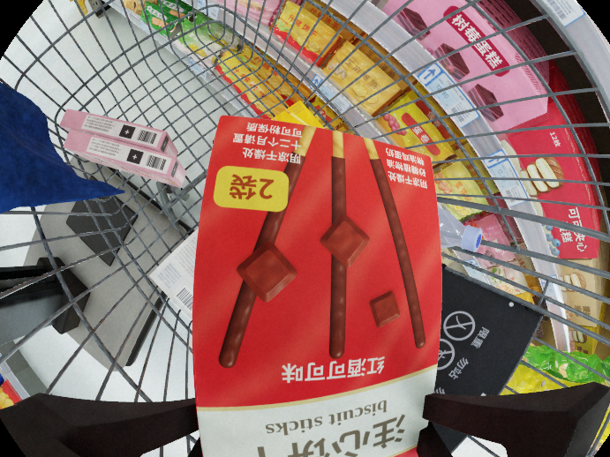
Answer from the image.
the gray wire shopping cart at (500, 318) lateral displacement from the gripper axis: right: 8 inches
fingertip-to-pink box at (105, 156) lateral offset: left: 9 inches
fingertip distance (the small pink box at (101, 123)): 13 inches
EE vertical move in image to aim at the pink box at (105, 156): up
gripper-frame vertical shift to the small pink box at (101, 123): up: 8 inches
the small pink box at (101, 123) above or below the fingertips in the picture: above
